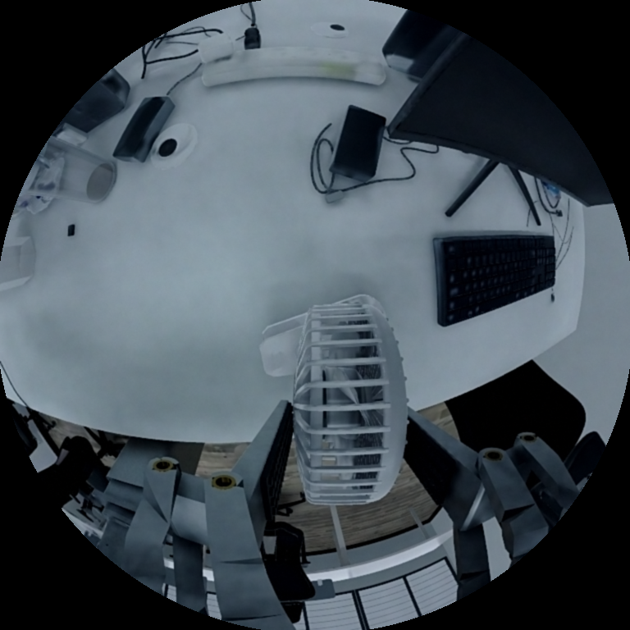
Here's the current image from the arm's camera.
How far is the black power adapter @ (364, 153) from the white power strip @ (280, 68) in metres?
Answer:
0.183
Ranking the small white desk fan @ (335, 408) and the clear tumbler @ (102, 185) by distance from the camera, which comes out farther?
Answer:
clear tumbler
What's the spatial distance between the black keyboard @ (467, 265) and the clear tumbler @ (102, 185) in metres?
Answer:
0.537
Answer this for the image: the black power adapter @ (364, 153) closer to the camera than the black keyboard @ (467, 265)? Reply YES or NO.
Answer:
YES
